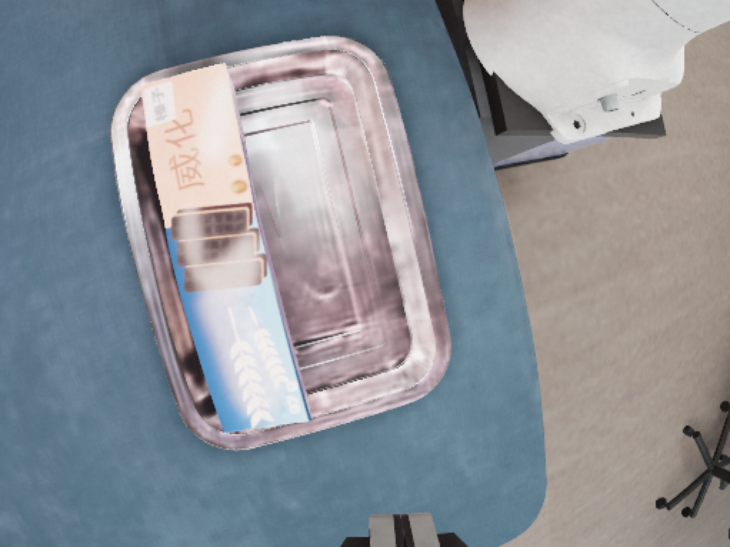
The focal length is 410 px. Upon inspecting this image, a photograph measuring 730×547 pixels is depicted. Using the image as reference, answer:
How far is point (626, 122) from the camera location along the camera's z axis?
296 mm

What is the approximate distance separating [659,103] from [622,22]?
20.0 cm

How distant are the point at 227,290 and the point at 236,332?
2.2 centimetres

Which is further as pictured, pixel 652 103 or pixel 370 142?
pixel 652 103

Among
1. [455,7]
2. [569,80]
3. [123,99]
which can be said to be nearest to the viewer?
[123,99]

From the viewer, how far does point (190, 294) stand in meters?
0.202

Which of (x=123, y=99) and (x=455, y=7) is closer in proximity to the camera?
(x=123, y=99)

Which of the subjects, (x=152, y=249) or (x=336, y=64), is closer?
(x=152, y=249)

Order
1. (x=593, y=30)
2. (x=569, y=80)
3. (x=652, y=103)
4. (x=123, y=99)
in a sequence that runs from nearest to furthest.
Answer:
(x=593, y=30) < (x=123, y=99) < (x=569, y=80) < (x=652, y=103)

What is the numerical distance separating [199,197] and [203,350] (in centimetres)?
8.1

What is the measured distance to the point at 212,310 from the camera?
0.204 m

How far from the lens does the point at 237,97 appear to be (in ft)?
0.807

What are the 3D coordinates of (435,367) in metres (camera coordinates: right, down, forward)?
(0.047, 0.063, 0.267)

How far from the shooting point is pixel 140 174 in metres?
0.223

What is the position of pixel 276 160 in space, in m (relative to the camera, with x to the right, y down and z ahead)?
(-0.057, -0.073, 0.254)

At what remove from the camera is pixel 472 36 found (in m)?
0.266

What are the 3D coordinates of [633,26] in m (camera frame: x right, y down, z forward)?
(0.153, -0.140, 0.168)

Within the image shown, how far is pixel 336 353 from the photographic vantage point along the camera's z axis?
0.877 ft

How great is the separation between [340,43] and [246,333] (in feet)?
0.634

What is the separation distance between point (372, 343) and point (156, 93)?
206 mm

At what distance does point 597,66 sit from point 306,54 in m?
0.189

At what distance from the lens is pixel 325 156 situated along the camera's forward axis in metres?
0.260

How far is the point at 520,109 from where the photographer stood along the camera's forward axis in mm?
275
